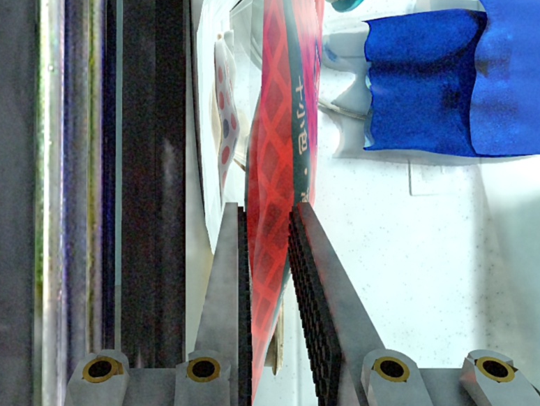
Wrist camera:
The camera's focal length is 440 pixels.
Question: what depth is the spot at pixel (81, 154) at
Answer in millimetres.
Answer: 242

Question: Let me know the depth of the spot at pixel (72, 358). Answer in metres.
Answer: 0.245

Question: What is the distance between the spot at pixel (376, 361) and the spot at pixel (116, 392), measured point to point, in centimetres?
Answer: 4.6

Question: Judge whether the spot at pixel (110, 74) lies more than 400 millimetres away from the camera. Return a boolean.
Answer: False

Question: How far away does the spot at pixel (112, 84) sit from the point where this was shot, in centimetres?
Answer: 24.9

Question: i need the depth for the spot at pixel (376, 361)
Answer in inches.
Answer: 3.3

